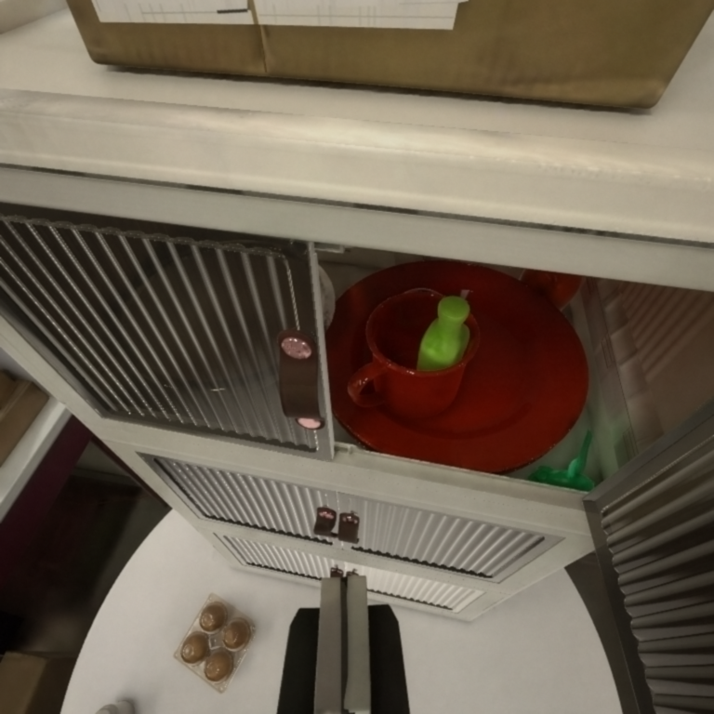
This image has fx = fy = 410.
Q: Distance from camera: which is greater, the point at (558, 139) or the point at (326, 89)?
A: The point at (326, 89).
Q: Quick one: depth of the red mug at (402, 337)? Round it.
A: Approx. 16 in.
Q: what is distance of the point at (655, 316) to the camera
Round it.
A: Approx. 13 in.
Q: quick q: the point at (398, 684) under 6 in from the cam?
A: Yes.
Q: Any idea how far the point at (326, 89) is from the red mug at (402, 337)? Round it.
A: Approx. 9 in.
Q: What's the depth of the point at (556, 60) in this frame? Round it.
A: Approx. 6 in.
